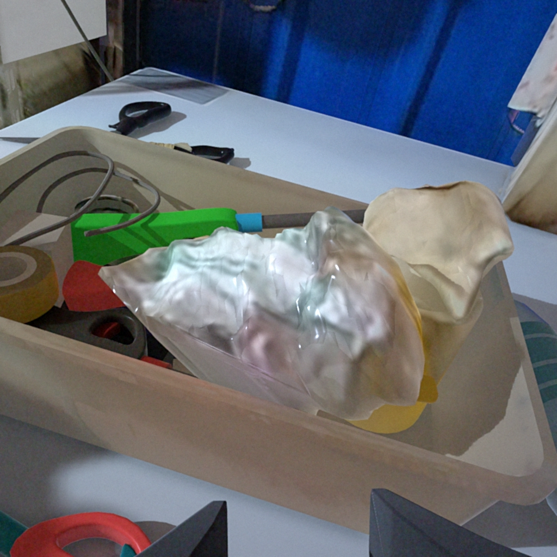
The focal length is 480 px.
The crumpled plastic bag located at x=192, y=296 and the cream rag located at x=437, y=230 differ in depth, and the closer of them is the crumpled plastic bag.
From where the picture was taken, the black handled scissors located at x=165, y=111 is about 593 millimeters away.
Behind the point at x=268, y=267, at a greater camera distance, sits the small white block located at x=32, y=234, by 61 millimeters.
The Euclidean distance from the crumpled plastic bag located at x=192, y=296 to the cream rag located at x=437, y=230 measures 134 millimeters.
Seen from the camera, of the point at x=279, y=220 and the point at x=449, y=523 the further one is the point at x=279, y=220.
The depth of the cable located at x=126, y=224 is 284 millimeters.
